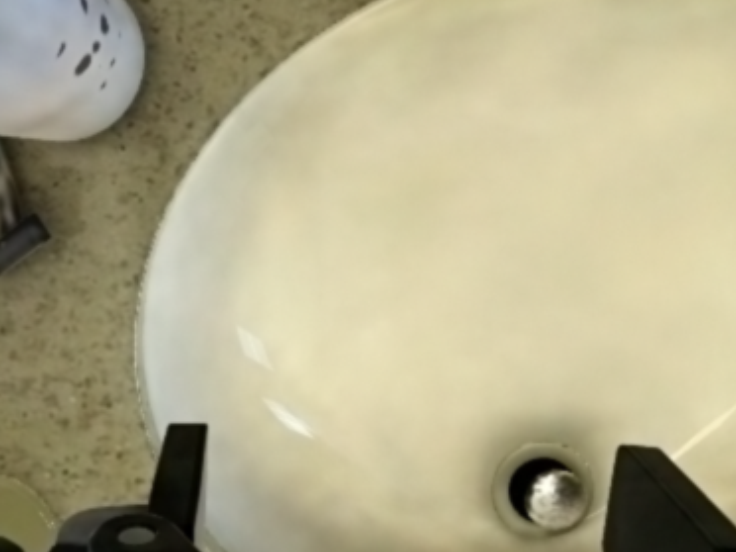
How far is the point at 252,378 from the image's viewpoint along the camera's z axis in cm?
52.3

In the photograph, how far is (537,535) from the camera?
0.59m

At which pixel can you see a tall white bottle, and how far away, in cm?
[36,18], 23.2 cm

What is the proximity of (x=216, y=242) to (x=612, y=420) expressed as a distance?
26.8 centimetres

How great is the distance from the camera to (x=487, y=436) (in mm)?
582

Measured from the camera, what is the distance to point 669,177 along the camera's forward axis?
54.5 centimetres

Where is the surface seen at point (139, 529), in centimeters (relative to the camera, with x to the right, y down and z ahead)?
(-2.9, 3.2, 11.5)

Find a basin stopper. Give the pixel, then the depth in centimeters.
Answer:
(552,509), 57.7 centimeters

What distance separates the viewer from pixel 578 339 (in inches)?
22.65

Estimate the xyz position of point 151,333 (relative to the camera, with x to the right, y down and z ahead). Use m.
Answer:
(-0.106, 0.028, 0.449)

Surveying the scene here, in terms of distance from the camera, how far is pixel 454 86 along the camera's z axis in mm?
508

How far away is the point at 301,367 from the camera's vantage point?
0.54 meters

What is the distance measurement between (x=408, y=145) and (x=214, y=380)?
0.549 ft

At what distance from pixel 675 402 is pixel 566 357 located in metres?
0.07

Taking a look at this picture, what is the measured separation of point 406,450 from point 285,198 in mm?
176

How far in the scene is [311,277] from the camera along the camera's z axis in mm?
534
